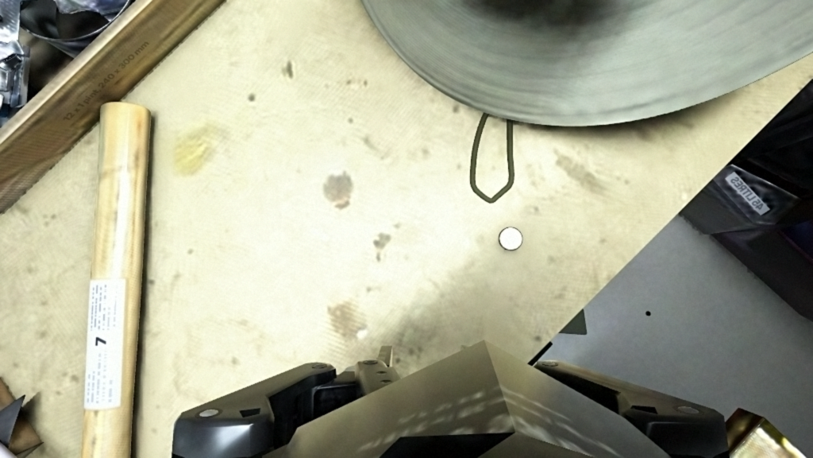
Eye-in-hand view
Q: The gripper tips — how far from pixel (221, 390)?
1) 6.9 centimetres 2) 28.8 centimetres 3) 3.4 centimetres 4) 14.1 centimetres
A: 4) 14.1 centimetres
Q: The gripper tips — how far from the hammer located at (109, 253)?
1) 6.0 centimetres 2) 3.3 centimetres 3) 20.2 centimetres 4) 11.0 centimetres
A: 3) 20.2 centimetres
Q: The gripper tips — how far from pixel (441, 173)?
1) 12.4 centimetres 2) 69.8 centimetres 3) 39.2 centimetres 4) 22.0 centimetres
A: 1) 12.4 centimetres
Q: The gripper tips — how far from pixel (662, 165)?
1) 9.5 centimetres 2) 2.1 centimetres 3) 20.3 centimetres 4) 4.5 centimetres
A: 3) 20.3 centimetres
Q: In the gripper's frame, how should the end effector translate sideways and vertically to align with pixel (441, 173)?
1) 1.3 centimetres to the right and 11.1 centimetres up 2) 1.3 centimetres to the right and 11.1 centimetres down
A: 1) 1.3 centimetres to the right and 11.1 centimetres up
